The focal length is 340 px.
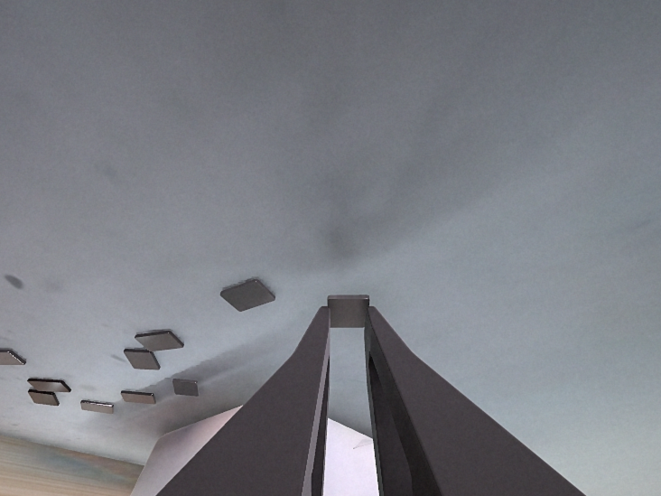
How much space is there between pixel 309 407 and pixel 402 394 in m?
0.018

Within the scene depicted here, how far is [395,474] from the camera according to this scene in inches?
3.42

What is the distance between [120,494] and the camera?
0.951ft

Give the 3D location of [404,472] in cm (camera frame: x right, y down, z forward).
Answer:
(1.9, 5.9, 8.7)

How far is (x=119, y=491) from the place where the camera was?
290 millimetres

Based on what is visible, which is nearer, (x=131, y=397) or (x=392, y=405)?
(x=392, y=405)

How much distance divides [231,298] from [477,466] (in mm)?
109

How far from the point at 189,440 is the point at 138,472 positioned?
140 millimetres

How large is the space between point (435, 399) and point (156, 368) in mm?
165

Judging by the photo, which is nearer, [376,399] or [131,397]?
[376,399]

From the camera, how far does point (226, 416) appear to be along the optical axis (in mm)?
215

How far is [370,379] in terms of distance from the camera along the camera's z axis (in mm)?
102

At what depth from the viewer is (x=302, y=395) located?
64mm

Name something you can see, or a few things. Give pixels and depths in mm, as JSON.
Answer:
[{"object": "small dark plate", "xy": [350, 311], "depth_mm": 112}]

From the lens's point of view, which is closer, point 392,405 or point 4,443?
point 392,405

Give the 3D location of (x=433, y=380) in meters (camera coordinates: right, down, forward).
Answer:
(0.021, 0.028, 0.069)

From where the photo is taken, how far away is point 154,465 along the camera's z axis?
0.229 m

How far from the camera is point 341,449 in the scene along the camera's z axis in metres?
0.219
